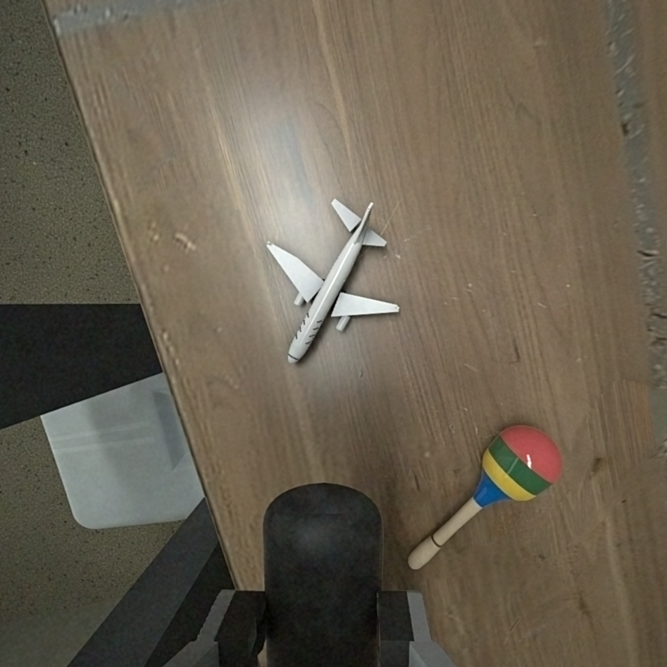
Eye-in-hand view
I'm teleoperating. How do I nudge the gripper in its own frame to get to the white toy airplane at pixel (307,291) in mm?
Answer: Left by 35 mm; up by 111 mm; forward by 189 mm.
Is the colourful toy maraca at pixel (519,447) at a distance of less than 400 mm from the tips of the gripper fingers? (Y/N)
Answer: Y.
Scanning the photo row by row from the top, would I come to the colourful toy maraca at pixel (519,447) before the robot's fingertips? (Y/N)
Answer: Y.
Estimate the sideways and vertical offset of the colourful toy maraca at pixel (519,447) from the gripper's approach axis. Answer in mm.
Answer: Right by 149 mm; down by 22 mm.
